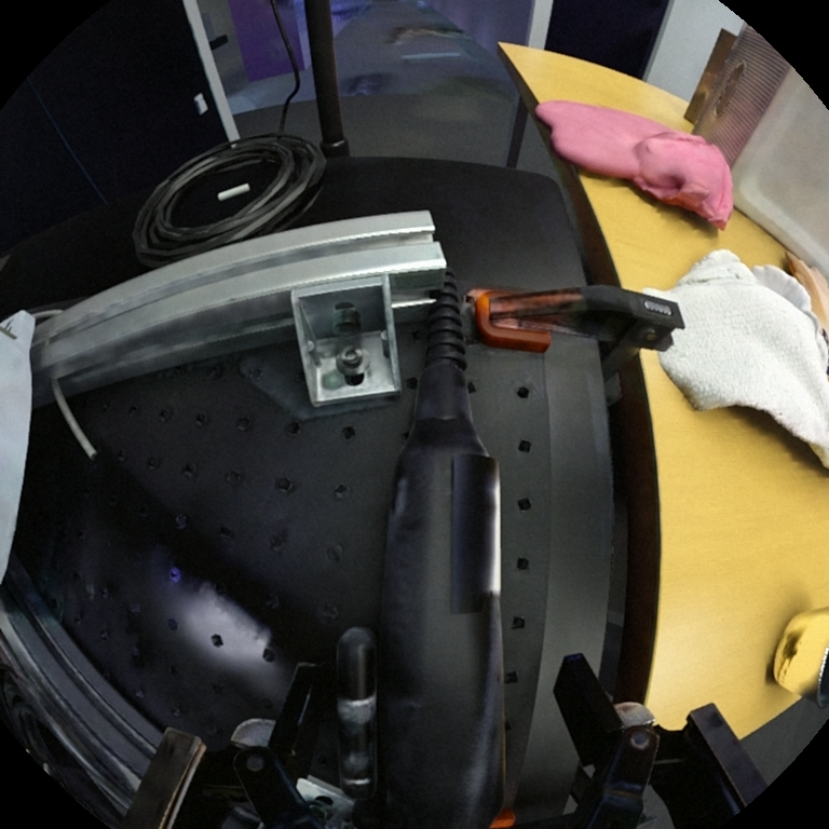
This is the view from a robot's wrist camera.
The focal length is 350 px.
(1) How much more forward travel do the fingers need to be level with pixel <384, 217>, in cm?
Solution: about 5.7 cm
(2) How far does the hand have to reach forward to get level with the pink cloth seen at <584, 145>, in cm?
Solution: about 17.6 cm
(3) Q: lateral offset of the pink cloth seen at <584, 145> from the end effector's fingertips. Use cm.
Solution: right: 15.3 cm
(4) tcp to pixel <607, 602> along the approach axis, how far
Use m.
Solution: about 0.028 m
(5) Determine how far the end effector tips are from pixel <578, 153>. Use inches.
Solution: about 15.4 in
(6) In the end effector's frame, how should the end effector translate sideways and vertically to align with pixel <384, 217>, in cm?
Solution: left: 2.4 cm, up: 17.5 cm
